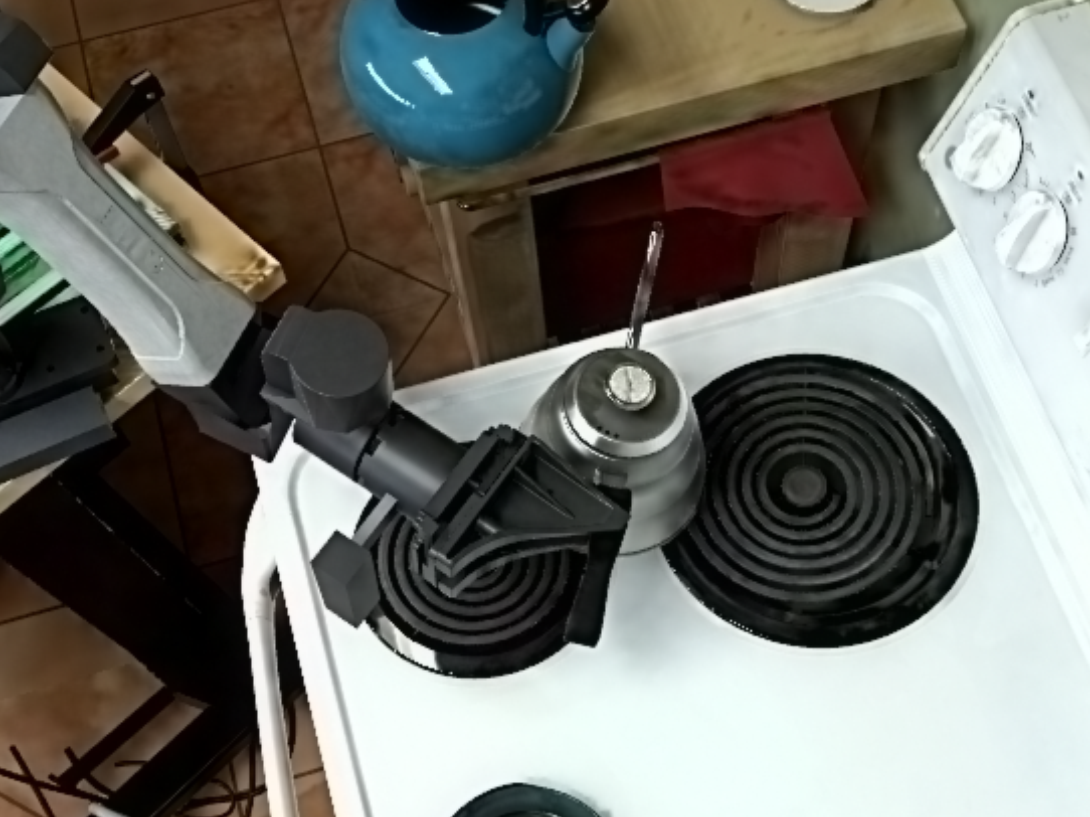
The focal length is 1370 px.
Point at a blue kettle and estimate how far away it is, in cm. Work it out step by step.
Position in the image: (433, 77)
Endpoints: (351, 0), (579, 79)
Apparent size = sqrt((579 - 351)**2 + (79 - 0)**2) = 241 px
Actual size ~ 19.4 cm
Depth = focal length * actual size / apparent size = 1370 * 19.4 / 241 = 110.3 cm
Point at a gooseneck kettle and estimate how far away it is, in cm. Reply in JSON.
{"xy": [668, 504], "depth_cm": 94.2}
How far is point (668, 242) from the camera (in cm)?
158.8
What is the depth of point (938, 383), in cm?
106.9
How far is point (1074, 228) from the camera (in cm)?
87.2
